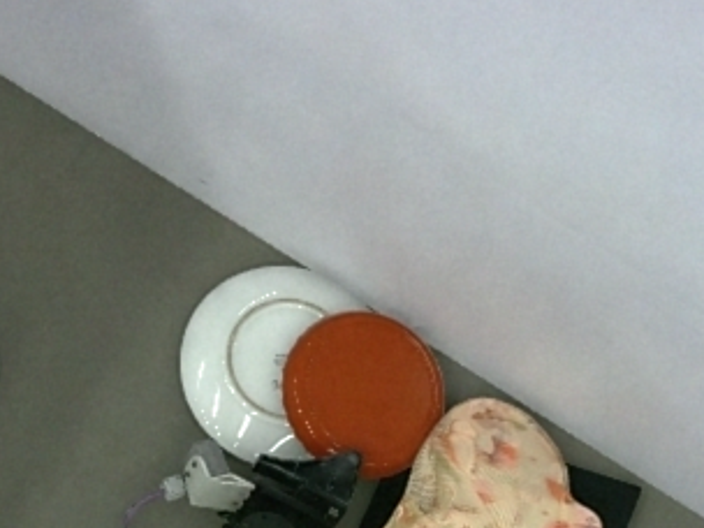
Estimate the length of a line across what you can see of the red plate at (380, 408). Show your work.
Physical span ≈ 16.7 cm
Edges: (287, 354), (435, 428)
Apparent span = √((435 − 287)² + (428 − 354)²) = 165 px
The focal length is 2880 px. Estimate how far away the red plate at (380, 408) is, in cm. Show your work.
Depth = focal length × physical span / apparent span = 2880 × 16.7 / 165 = 291.5 cm
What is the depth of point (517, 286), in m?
2.725
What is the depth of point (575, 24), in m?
2.259
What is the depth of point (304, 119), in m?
2.667
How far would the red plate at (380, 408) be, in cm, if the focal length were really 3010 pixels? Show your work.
Depth = focal length × physical span / apparent span = 3010 × 16.7 / 165 = 304.6 cm
